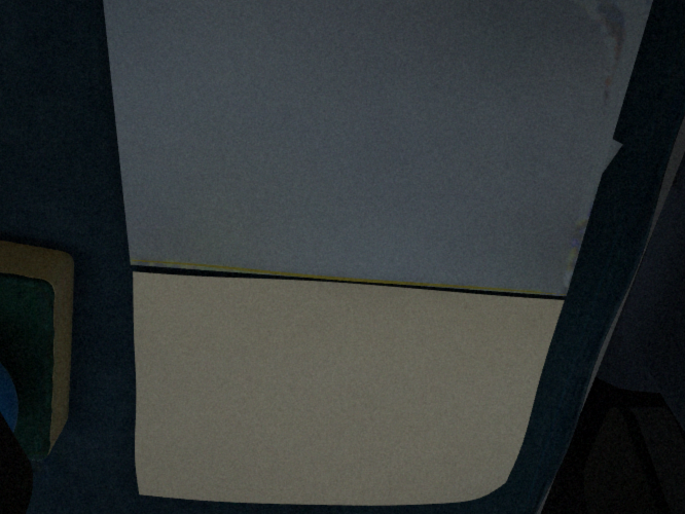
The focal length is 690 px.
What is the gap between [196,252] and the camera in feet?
1.046

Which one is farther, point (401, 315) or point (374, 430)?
point (374, 430)

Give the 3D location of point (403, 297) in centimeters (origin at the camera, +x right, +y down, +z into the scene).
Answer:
(3.0, 2.0, 33.4)

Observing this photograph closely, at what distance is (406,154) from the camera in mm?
297

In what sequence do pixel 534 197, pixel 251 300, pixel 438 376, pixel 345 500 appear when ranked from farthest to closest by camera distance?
pixel 345 500
pixel 438 376
pixel 251 300
pixel 534 197

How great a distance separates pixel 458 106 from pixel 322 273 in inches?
3.90

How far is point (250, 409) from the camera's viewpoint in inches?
14.35

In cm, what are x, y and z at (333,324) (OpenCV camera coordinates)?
(-0.4, 3.4, 34.1)

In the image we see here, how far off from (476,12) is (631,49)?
65mm

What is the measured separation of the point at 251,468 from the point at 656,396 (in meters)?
0.581

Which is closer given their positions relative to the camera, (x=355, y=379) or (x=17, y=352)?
(x=17, y=352)

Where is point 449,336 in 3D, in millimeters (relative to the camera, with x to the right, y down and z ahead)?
(54, 40, 344)

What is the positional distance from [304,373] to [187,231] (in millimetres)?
97

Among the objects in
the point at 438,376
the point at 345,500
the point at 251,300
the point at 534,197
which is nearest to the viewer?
the point at 534,197

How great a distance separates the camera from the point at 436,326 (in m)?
0.342

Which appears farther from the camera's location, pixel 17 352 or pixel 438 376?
pixel 438 376

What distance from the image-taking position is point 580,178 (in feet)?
0.995

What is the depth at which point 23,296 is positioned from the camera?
0.299 metres

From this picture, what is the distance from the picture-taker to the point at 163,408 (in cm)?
36.4

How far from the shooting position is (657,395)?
78.7cm

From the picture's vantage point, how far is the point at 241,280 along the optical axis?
1.074 ft

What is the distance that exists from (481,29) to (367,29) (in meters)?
0.045

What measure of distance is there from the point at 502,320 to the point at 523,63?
126 mm
